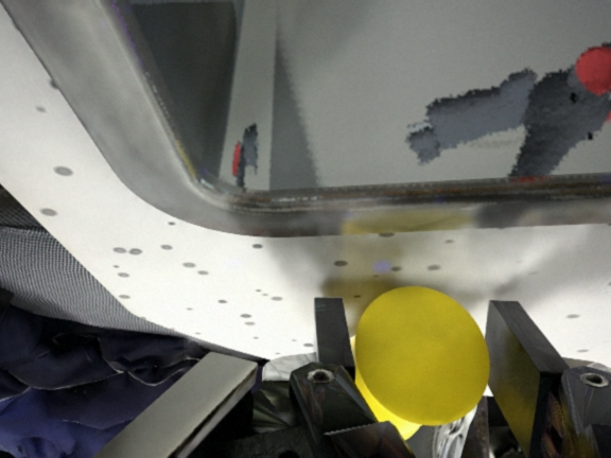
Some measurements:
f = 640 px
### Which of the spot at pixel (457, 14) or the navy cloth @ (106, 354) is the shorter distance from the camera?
The spot at pixel (457, 14) is nearer the lens.

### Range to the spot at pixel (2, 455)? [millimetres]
Roughly 1113 mm from the viewpoint.

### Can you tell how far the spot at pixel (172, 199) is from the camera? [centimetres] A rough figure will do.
12 cm, roughly.

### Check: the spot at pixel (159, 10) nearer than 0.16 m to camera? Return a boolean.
true

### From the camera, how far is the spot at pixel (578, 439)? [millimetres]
Roughly 105 mm.

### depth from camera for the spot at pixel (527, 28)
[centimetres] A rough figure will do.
Around 13 cm.

